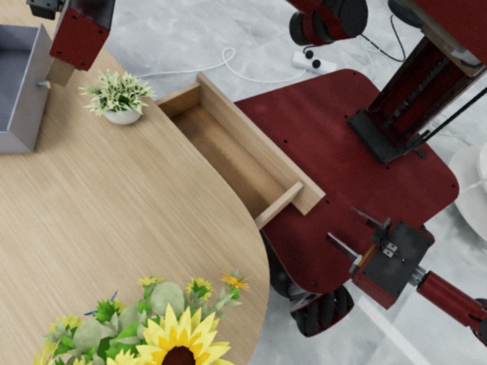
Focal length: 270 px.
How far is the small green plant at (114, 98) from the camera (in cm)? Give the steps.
Actual size ≈ 8.5 cm
Edges: (106, 117), (126, 72)
Size in the image = √((126 - 106)² + (117 - 72)²) = 49 px
Depth = focal length · actual size / size in the image = 270 · 8.5 / 49 = 46.8 cm
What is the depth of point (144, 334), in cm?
25.8
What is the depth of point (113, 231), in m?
0.415
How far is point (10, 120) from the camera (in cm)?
39.0
